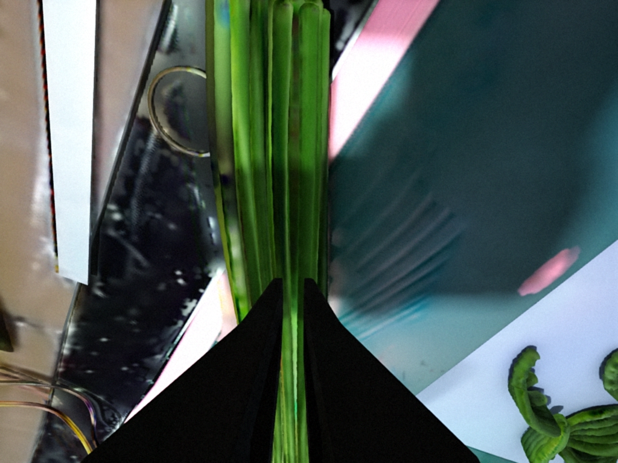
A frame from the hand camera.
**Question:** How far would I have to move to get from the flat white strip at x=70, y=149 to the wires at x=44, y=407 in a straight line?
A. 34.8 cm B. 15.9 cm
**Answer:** B. 15.9 cm

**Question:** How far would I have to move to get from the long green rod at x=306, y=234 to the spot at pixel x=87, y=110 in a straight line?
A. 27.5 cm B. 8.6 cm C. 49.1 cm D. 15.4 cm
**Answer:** B. 8.6 cm

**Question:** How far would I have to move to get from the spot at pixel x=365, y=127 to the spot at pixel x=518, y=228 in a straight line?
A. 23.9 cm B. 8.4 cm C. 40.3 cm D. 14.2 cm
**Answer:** B. 8.4 cm

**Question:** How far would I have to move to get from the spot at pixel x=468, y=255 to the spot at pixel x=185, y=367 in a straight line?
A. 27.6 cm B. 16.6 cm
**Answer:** B. 16.6 cm

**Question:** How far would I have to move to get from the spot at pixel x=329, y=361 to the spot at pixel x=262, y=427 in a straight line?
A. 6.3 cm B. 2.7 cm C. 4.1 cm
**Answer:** C. 4.1 cm

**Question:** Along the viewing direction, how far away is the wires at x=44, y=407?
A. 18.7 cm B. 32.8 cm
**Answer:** A. 18.7 cm

